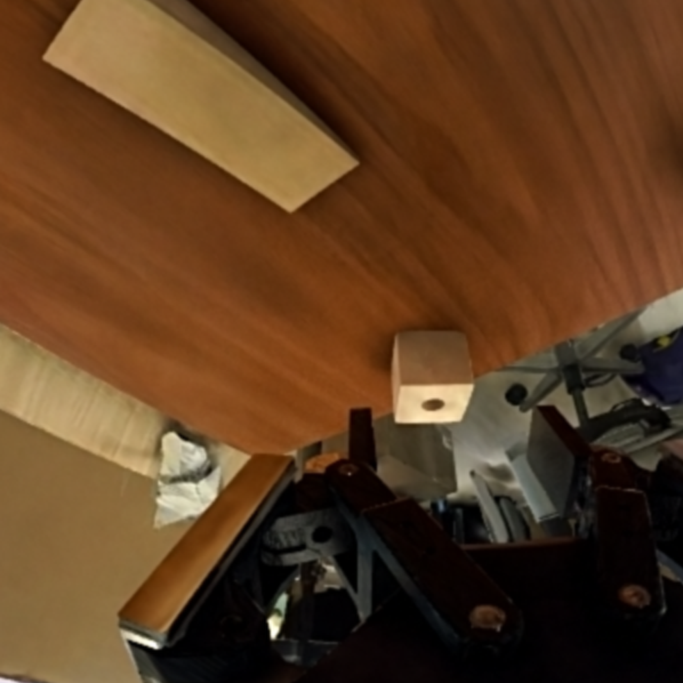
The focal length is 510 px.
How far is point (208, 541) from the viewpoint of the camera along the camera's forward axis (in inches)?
3.38

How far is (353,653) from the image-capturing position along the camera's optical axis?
6.9 cm

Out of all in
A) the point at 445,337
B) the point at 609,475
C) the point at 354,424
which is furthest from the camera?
the point at 445,337

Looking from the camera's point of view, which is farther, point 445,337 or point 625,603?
point 445,337

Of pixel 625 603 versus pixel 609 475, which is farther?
pixel 609 475

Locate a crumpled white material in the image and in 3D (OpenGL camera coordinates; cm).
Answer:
(198,486), at (-8.9, -8.8, -29.9)

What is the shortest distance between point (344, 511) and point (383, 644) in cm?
3.8

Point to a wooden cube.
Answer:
[425,377]

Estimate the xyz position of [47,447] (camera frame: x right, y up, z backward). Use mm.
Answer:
(-156, -54, -237)

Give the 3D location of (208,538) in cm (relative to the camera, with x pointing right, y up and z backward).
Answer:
(-2.4, -3.6, -8.7)

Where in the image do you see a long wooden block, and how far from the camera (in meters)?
[281,144], 0.139 meters

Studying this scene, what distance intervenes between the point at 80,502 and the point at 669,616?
271 millimetres

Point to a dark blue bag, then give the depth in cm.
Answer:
(676, 363), 131.8 cm

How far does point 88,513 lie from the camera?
9.74 inches

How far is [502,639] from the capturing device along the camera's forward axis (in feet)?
0.202

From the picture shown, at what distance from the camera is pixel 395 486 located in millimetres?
1609

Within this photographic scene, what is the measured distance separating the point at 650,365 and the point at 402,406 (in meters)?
1.464

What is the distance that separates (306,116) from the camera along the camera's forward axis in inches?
5.22

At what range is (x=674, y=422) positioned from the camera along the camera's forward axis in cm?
78.4

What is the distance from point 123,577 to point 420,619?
0.244 meters

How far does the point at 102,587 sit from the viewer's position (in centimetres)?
24.2
